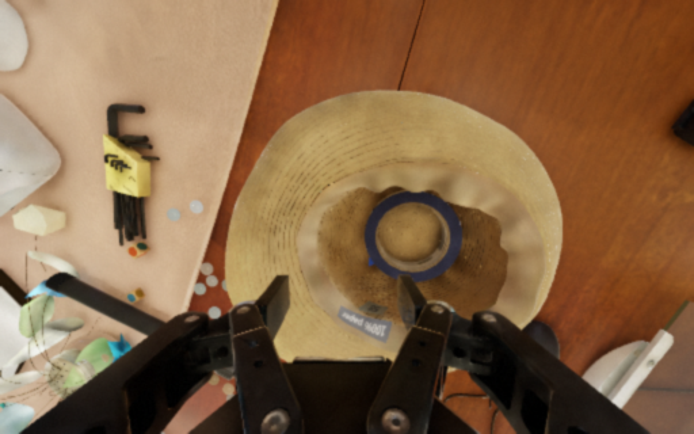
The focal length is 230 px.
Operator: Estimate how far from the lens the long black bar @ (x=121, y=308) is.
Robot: ~34.7 centimetres
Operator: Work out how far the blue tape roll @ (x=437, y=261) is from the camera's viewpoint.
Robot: ~26.7 centimetres
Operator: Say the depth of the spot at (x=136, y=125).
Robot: ~32.3 centimetres
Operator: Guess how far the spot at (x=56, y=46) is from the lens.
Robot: ~31.7 centimetres
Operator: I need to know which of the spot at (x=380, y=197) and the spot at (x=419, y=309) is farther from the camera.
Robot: The spot at (x=380, y=197)
